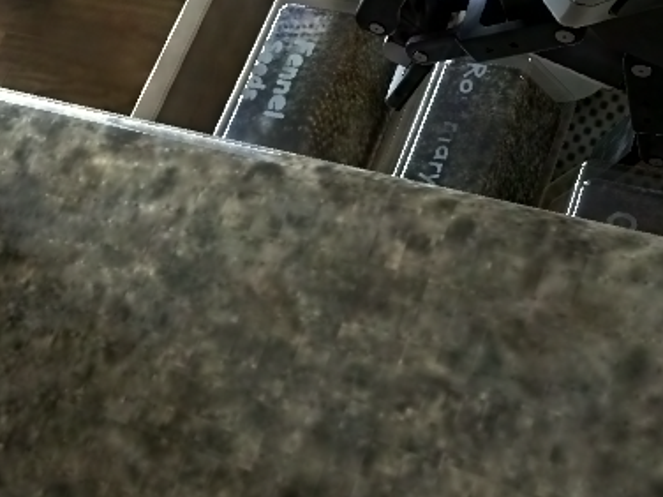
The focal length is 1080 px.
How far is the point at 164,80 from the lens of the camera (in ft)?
1.400

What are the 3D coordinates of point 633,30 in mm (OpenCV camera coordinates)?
(79, -57, 289)

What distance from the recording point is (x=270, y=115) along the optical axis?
0.422 meters

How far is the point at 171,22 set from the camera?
154.6 cm

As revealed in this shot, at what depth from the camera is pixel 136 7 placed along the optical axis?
157.4 cm

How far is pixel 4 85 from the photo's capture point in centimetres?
158.1

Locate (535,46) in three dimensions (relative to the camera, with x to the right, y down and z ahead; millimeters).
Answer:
(63, -63, 340)

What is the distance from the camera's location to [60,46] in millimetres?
1583

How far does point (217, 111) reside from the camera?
18.29 inches

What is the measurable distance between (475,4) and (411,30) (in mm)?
24

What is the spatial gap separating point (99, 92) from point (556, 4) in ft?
4.497

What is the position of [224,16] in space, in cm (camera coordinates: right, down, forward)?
(-4.5, -9.8, 45.0)

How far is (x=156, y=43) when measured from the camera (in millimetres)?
1538

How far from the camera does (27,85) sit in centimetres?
156.9
